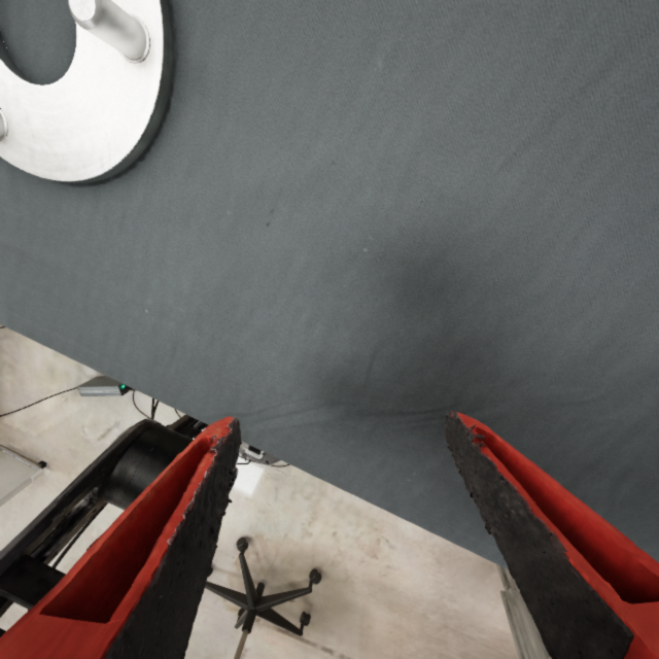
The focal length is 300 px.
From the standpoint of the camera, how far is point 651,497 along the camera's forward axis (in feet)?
0.60

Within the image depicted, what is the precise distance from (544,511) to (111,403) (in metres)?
1.78

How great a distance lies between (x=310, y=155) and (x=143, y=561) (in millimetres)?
161

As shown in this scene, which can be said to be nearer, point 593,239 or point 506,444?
point 506,444

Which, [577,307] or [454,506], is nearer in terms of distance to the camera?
[577,307]

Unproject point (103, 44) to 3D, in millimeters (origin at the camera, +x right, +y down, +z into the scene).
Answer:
(-104, -131, 141)

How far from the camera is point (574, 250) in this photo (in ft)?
0.48

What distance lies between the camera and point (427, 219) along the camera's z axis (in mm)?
151

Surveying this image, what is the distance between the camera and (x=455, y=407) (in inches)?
7.19

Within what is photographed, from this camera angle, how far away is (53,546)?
0.38 meters

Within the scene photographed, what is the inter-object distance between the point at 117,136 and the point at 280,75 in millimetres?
87

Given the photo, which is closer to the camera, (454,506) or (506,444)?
(506,444)

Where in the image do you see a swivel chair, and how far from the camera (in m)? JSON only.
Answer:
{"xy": [241, 546], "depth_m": 1.569}

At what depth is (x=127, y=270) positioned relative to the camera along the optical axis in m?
0.19

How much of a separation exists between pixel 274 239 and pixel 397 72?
0.09 m

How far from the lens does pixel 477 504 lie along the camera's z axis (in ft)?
0.25

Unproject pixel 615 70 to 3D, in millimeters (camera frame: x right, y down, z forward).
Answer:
(114, -104, 122)

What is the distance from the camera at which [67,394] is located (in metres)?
1.47
